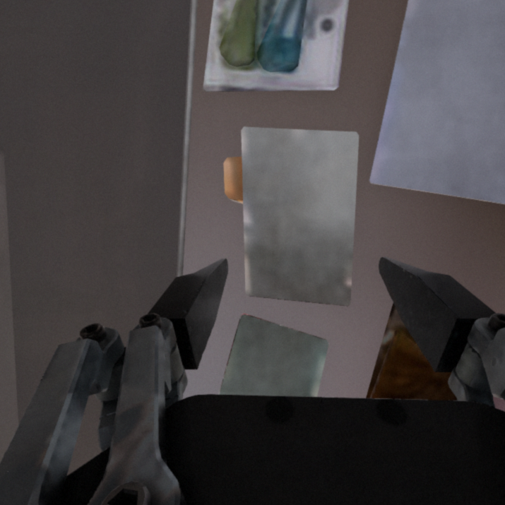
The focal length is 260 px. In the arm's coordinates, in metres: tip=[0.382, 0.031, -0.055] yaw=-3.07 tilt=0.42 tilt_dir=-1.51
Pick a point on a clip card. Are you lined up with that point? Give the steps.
Clip card: at (313, 253)
Going straight down, the gripper lands at: (300, 260)
Error right in the picture ≈ 0.007 m
Error up in the picture ≈ 0.003 m
Picture right, in the arm's axes = (cos(yaw), sin(yaw)) = (cos(-3.07), sin(-3.07)) = (-0.997, -0.072)
Picture up, in the arm's axes = (-sin(yaw), cos(yaw)) = (0.072, -0.997)
Move = error right * picture right + error up * picture up = 0.007 * (-0.997, -0.072) + 0.003 * (0.072, -0.997) = (-0.007, -0.003) m
Target = tip + move = (0.382, 0.031) + (-0.007, -0.003) = (0.375, 0.028) m
Distance to move = sqrt((-0.007)^2 + (-0.003)^2) = 0.008 m
Lined up (within 0.02 m)? 0.008 < 0.02, so yes
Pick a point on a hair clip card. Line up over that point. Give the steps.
Hair clip card: at (268, 14)
Going straight down, the gripper lands at: (300, 260)
Error right in the picture ≈ -0.016 m
Error up in the picture ≈ 0.125 m
Picture right, in the arm's axes = (cos(yaw), sin(yaw)) = (cos(-3.07), sin(-3.07)) = (-0.997, -0.072)
Picture up, in the arm's axes = (-sin(yaw), cos(yaw)) = (0.072, -0.997)
Move = error right * picture right + error up * picture up = -0.016 * (-0.997, -0.072) + 0.125 * (0.072, -0.997) = (0.025, -0.123) m
Target = tip + move = (0.382, 0.031) + (0.025, -0.123) = (0.407, -0.092) m
Distance to move = sqrt(0.025^2 + (-0.123)^2) = 0.126 m
Already lined up (within 0.02 m)? 0.126 >= 0.02, so no
